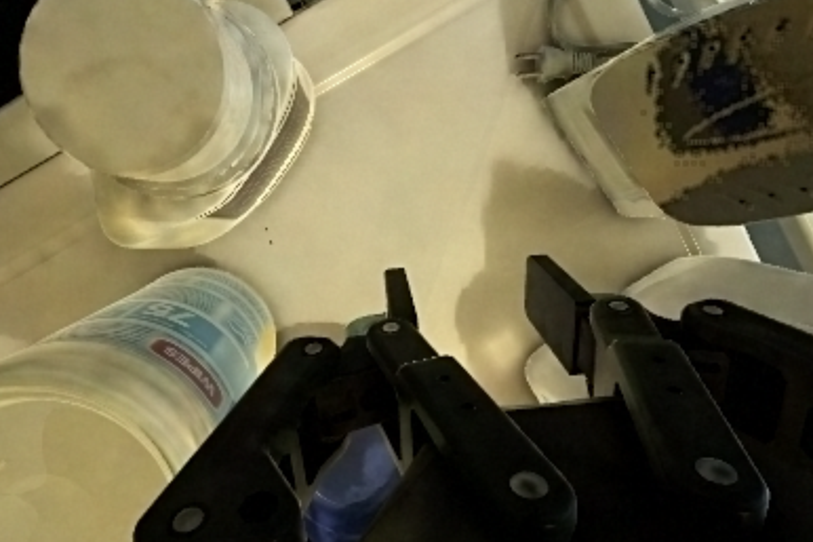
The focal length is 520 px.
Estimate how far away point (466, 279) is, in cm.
39.0
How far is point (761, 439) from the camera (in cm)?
10.9
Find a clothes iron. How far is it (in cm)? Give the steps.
Position in the image: (670, 121)
Edges: (717, 4), (781, 219)
Apparent span = sqrt((781 - 717)^2 + (219 - 4)^2) = 224 px
Actual span: about 11.4 cm
Depth = focal length * actual span / apparent span = 520 * 11.4 / 224 = 26.5 cm
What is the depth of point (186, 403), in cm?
18.6
